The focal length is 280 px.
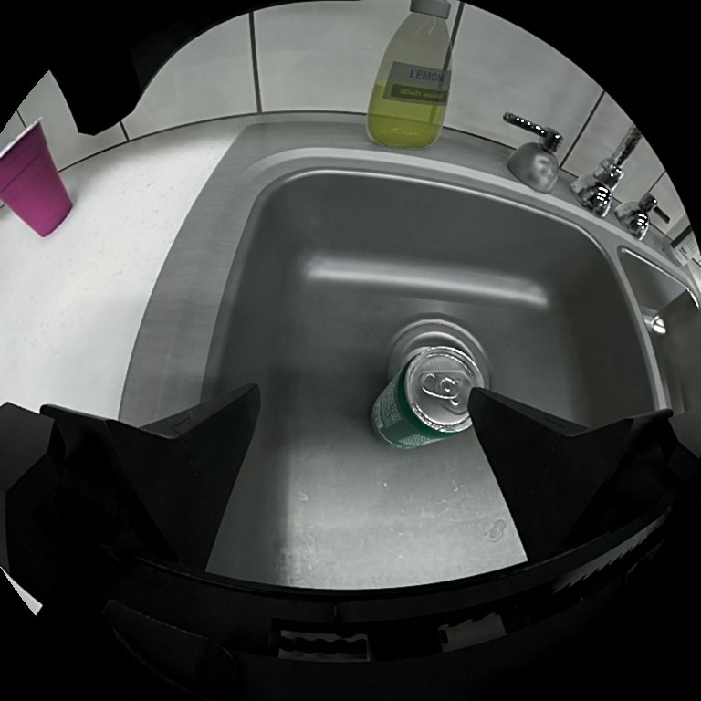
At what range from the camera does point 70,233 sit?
164 millimetres

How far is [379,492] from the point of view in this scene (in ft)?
0.75

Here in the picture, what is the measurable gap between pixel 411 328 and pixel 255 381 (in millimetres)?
174

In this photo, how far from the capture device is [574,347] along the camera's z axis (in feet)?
0.87

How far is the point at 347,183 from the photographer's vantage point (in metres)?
0.21

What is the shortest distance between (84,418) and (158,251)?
6.65 inches

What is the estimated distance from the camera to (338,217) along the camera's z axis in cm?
24.9

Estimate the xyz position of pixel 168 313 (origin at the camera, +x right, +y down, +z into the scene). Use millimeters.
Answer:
(-101, -21, 135)

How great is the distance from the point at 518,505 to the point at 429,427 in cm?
8.3

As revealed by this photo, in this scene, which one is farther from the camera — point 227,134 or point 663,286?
point 663,286

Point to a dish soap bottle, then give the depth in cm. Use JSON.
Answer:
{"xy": [400, 117], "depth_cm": 17.9}

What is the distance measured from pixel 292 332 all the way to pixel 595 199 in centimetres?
37.7

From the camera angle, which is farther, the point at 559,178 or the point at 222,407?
the point at 559,178

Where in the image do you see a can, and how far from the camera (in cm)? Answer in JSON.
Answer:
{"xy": [412, 413], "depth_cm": 15.7}

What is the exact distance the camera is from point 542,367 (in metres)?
0.28

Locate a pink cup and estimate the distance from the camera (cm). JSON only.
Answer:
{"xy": [58, 216], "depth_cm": 16.2}

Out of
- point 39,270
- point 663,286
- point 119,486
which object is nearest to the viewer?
point 119,486

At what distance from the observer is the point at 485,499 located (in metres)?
0.23

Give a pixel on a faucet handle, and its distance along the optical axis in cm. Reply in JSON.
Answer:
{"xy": [549, 134], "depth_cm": 16.9}

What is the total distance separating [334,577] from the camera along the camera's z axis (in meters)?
0.19

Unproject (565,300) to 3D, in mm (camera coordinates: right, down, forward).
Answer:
(269, -62, 280)
